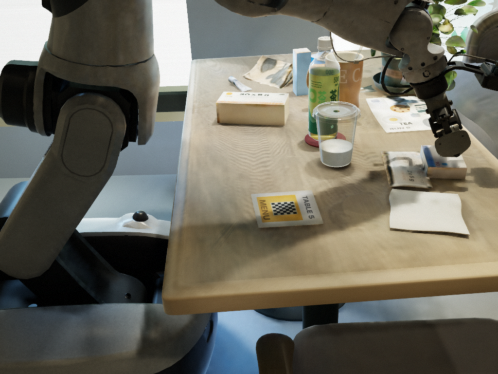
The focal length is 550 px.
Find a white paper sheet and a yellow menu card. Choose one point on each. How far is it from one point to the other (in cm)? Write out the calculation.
White paper sheet: at (421, 208), depth ≈ 93.4 cm
Yellow menu card: at (283, 210), depth ≈ 95.2 cm
Offset in the image plane ≈ 23.4 cm
Depth offset = 95.2 − 93.4 = 1.8 cm
Distance = √(offset in the image plane² + depth offset²) = √(23.4² + 1.8²) = 23.5 cm
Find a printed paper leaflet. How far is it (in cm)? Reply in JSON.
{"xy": [392, 116], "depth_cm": 129.7}
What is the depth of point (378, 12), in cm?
86.1
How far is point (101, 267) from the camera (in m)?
1.512
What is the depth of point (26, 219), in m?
1.226
